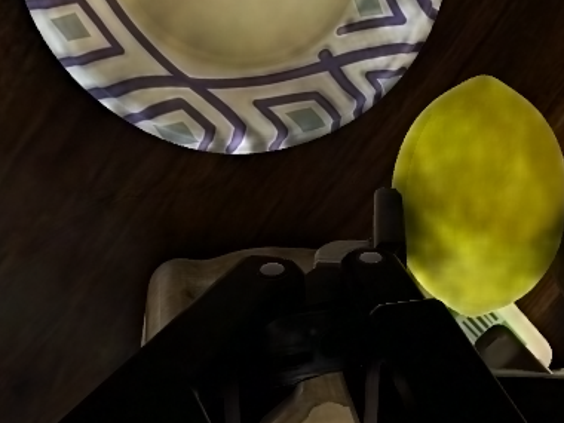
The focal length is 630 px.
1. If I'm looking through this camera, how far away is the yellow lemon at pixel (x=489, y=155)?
Estimated at 140 mm.
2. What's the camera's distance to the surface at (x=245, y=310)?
It's 106 mm away.
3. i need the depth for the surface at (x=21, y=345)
I'd say 303 mm.
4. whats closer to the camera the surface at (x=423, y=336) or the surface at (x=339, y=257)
The surface at (x=423, y=336) is nearer the lens.
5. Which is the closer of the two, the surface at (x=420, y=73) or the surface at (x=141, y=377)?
I'd say the surface at (x=141, y=377).
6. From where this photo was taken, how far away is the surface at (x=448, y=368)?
It's roughly 83 mm from the lens.
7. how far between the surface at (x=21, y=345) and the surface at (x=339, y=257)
Roughly 216 mm in a straight line.
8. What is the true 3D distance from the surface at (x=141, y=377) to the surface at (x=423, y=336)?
Around 39 mm, point to point.
